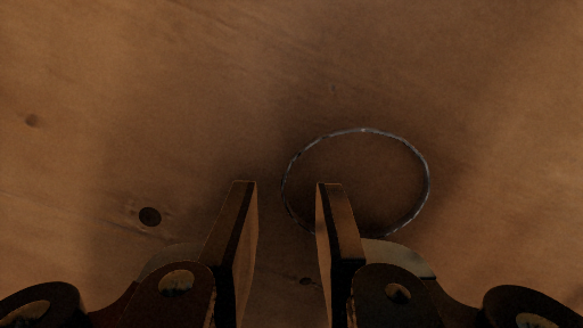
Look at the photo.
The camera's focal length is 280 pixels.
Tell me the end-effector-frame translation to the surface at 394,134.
3.5 cm right, 2.1 cm up and 1.0 cm forward
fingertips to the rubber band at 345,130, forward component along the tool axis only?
Approx. 1.0 cm
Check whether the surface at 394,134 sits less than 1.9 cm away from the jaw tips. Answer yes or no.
No
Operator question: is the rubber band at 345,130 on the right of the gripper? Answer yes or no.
Yes
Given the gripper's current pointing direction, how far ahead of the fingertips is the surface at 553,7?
Approx. 1.4 cm
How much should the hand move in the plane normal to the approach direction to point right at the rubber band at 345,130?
1.9 cm right and 2.3 cm up
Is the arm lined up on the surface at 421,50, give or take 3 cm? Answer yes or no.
No
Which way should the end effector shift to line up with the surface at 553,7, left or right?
Right
